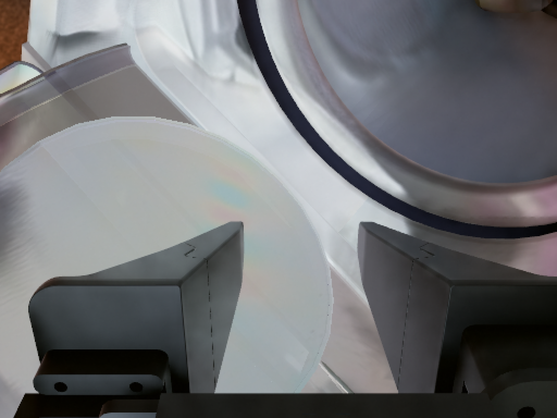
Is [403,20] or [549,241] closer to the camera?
[549,241]

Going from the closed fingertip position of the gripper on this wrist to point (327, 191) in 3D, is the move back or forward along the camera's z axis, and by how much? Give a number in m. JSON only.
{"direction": "forward", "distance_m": 0.147}

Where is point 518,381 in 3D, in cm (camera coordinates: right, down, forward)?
(3.9, 2.8, 10.0)

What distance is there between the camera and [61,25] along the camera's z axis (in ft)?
1.026

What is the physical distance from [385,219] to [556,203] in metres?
0.084

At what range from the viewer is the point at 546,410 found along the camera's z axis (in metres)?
0.103

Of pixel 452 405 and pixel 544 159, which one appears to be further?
pixel 544 159

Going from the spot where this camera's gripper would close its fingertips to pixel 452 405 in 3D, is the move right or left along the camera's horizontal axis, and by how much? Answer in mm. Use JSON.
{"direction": "right", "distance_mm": 18}

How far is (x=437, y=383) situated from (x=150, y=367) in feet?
0.185

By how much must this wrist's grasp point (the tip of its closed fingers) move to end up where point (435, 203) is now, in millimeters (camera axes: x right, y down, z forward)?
(77, -10, 141)

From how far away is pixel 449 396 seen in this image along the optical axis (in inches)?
3.58

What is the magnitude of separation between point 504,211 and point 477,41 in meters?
0.185

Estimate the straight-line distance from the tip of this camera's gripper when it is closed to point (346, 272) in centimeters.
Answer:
13.6

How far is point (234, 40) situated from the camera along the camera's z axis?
1.084ft

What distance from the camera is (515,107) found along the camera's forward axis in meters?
0.397

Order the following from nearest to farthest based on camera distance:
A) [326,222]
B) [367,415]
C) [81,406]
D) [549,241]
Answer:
[367,415]
[81,406]
[549,241]
[326,222]

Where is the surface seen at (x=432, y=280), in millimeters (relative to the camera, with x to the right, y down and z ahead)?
(30, 14, 123)

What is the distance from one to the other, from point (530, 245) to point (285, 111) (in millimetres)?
165

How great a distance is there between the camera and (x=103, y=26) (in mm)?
327

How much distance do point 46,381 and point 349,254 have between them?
8.77 inches

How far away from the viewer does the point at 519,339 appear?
114 mm

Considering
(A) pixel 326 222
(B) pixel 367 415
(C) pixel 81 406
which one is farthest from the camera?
(A) pixel 326 222

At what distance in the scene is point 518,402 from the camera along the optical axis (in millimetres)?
102

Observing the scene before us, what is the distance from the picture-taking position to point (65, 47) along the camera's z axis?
0.326 meters

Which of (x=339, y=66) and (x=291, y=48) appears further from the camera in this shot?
(x=339, y=66)

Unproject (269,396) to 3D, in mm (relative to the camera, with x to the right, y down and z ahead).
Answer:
(-1, 27, 91)

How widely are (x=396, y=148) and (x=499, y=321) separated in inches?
10.02
